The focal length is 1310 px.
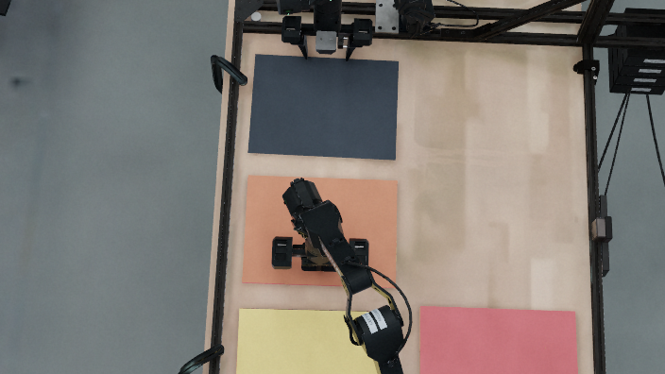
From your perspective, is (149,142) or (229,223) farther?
(149,142)

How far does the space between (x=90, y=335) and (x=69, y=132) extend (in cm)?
57.5

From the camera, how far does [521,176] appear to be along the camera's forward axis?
2688mm

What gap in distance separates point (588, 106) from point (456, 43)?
0.309m

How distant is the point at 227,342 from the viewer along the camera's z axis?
2549mm

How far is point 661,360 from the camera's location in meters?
3.369

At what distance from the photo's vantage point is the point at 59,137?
355.8 centimetres

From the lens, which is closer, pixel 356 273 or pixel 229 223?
pixel 356 273

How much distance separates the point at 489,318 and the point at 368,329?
45.9cm

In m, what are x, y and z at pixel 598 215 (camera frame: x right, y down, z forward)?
(0.535, 0.058, 2.638)

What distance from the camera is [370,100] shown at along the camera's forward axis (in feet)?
8.996

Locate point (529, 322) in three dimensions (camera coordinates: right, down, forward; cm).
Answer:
(38.6, 26.6, 256.9)

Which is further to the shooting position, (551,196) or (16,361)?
(16,361)

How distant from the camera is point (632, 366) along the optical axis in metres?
3.362

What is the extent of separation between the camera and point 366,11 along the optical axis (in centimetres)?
280.4

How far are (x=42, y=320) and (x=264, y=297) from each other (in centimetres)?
101.1

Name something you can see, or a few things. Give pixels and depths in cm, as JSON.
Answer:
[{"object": "dark navy paper", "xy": [283, 113], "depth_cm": 272.7}]

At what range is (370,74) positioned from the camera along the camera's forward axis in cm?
276.4
